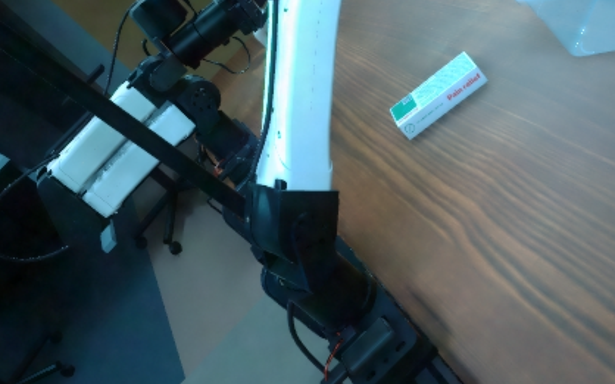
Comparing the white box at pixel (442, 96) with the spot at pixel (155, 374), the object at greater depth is the spot at pixel (155, 374).
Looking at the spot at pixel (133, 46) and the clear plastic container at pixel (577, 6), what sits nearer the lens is the clear plastic container at pixel (577, 6).
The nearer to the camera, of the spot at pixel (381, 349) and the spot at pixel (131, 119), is the spot at pixel (381, 349).
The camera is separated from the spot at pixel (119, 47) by 146.9cm.
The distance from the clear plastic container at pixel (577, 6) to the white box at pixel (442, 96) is 20.0cm.
